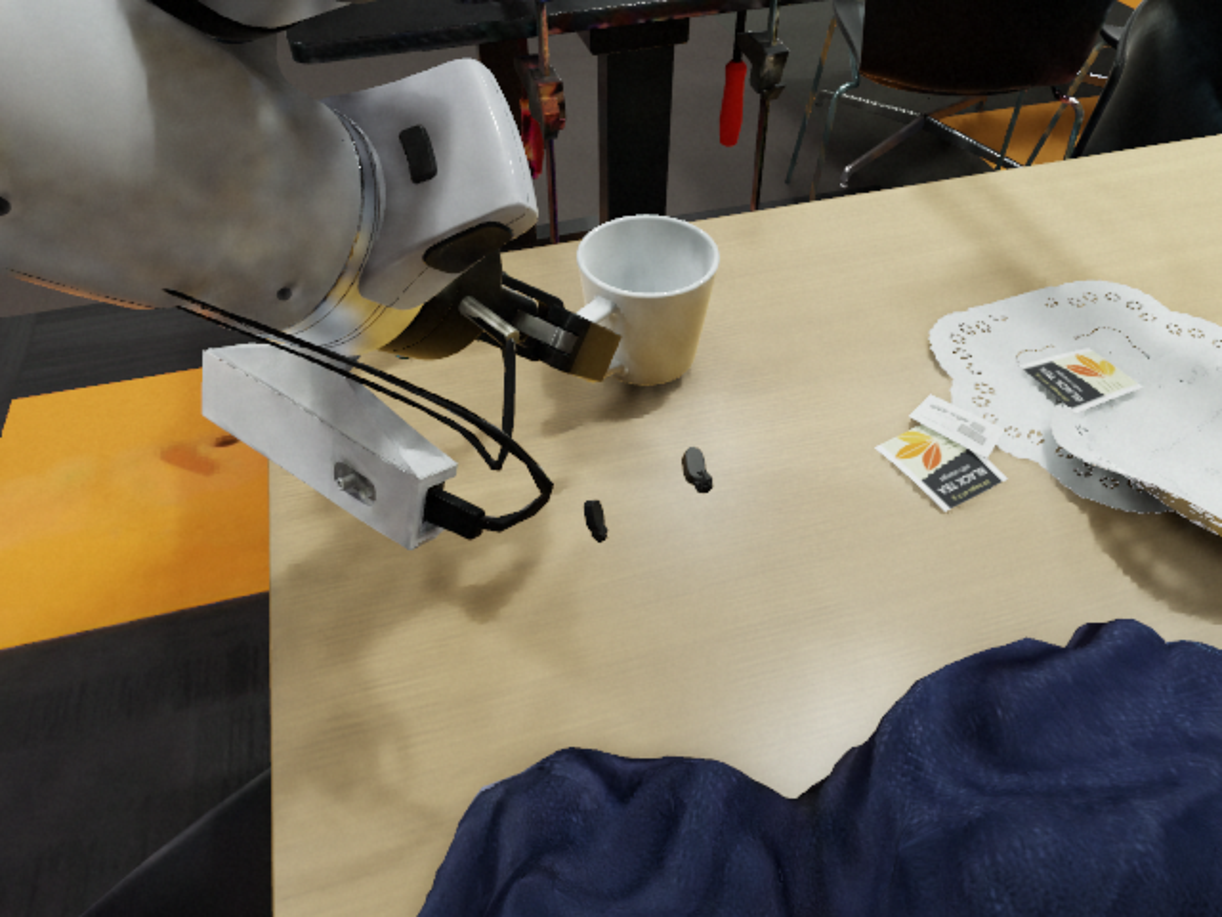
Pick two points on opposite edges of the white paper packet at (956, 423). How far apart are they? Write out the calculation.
Real size ≈ 5.6 cm
Endpoints: (920, 403), (995, 444)
Apparent size = sqrt((995 - 920)^2 + (444 - 403)^2) = 85 px
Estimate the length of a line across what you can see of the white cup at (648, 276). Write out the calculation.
Real size ≈ 11.9 cm
Endpoints: (648, 216), (648, 385)
Apparent size = 385 - 216 = 169 px
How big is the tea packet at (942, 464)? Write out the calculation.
Real size ≈ 6.2 cm
Endpoints: (906, 432), (977, 495)
Apparent size = sqrt((977 - 906)^2 + (495 - 432)^2) = 95 px
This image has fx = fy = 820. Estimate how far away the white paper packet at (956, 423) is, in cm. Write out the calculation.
Depth = focal length * real size / apparent size = 820 * 5.6 / 85 = 54.0 cm
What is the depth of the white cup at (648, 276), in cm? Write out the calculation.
Depth = focal length * real size / apparent size = 820 * 11.9 / 169 = 57.7 cm
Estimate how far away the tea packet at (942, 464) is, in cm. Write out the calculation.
Depth = focal length * real size / apparent size = 820 * 6.2 / 95 = 53.5 cm
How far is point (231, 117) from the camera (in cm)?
23.3
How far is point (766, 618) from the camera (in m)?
0.463
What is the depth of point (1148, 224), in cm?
73.5
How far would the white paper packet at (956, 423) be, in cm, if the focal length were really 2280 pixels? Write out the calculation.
Depth = focal length * real size / apparent size = 2280 * 5.6 / 85 = 150.2 cm
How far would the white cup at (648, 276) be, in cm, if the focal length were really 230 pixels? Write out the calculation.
Depth = focal length * real size / apparent size = 230 * 11.9 / 169 = 16.2 cm
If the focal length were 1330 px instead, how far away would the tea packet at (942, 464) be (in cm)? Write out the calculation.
Depth = focal length * real size / apparent size = 1330 * 6.2 / 95 = 86.8 cm
